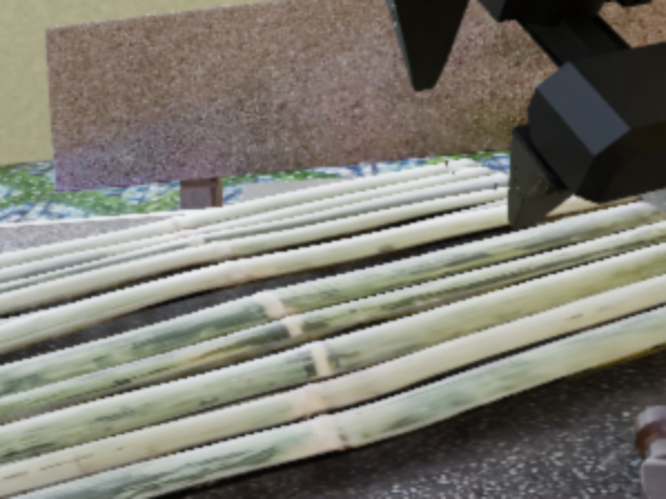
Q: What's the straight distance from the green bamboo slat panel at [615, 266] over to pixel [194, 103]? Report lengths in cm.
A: 91.6
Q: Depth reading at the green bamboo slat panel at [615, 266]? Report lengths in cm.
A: 57.6
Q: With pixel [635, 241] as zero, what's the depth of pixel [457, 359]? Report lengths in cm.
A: -12.6
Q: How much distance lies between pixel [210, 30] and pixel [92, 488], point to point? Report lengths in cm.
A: 107.2
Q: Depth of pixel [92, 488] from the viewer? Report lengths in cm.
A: 40.0
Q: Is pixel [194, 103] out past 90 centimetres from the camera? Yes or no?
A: Yes
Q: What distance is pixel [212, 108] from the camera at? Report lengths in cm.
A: 137.3
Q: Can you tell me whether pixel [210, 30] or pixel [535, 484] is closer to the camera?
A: pixel [535, 484]
